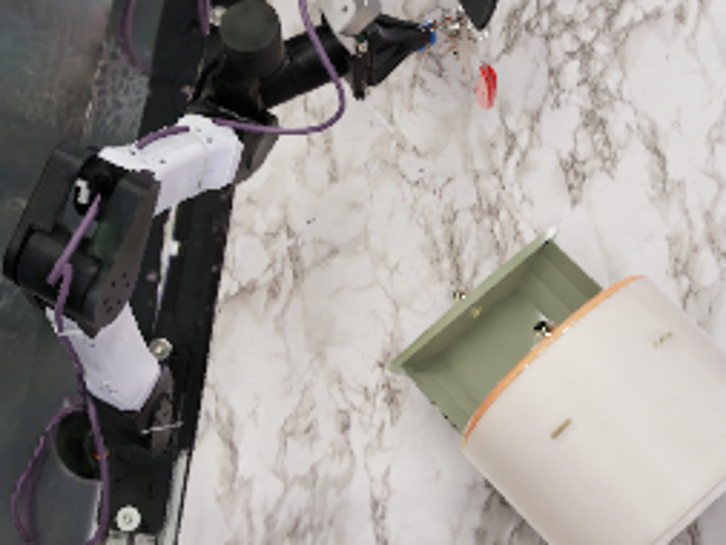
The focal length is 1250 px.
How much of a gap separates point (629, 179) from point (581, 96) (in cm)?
11.4

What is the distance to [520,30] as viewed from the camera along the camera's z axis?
1479mm

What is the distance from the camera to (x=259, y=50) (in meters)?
1.115

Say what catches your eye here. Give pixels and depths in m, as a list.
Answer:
- round cabinet (638, 400): 1.062 m

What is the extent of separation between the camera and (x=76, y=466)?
1.354 meters

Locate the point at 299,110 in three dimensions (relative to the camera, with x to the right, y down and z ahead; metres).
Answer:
(-0.074, -0.191, 1.468)

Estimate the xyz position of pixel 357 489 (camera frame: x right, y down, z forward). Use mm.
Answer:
(-8, 220, 1311)

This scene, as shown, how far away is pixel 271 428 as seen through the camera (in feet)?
4.395

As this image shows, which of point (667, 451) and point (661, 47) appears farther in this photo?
point (661, 47)

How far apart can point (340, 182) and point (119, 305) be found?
47.7 centimetres

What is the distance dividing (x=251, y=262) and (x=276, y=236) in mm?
42

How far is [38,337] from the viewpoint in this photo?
139.5cm

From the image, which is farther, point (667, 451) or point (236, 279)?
point (236, 279)

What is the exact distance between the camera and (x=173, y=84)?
1.494m

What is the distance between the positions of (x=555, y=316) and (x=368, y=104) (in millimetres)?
336

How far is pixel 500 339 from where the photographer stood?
132.5cm

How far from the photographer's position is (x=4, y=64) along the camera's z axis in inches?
60.11

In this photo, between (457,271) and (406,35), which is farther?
(457,271)
